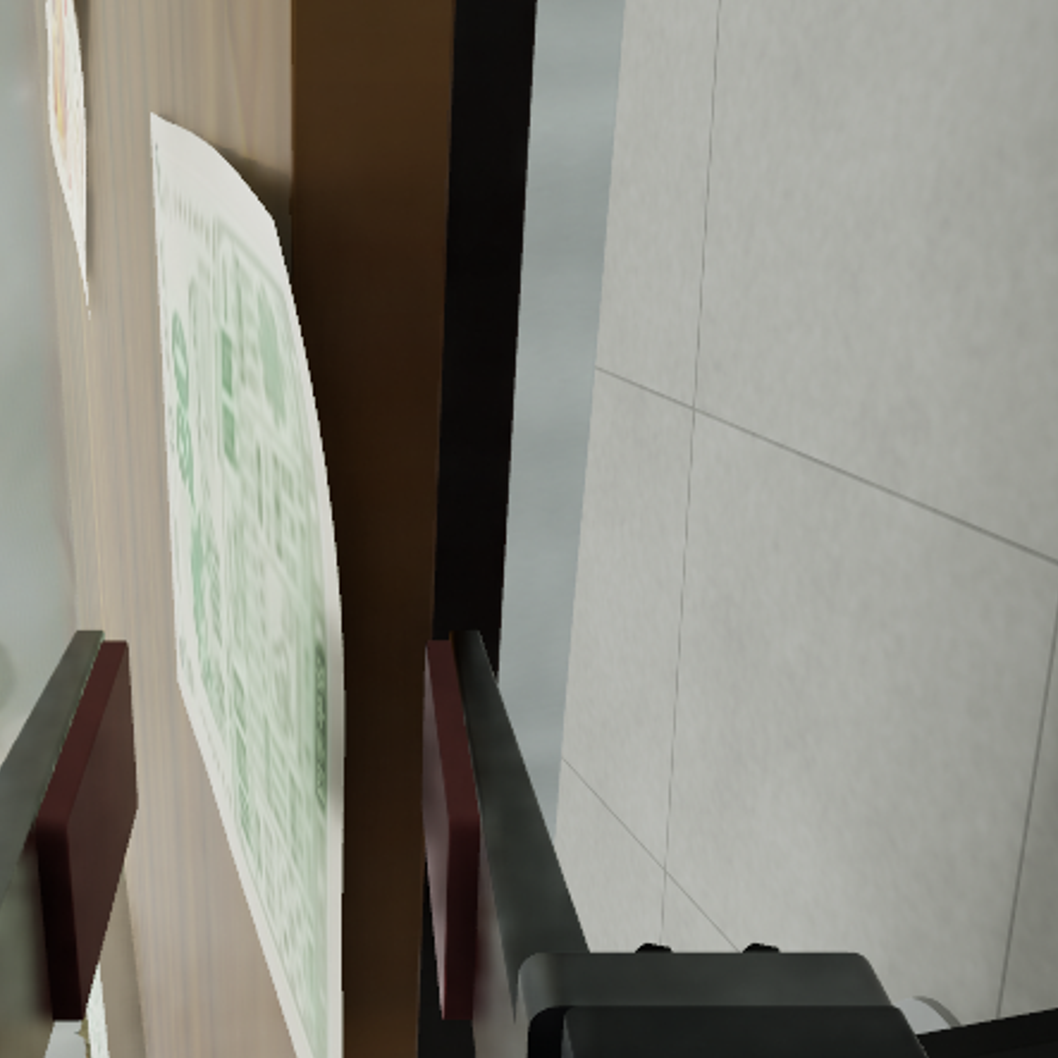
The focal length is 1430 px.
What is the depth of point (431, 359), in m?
0.183
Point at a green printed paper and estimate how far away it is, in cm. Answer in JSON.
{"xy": [254, 674], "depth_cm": 21.6}
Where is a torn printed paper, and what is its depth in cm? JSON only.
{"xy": [72, 101], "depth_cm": 48.4}
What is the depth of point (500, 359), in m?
0.240
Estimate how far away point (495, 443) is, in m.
0.246
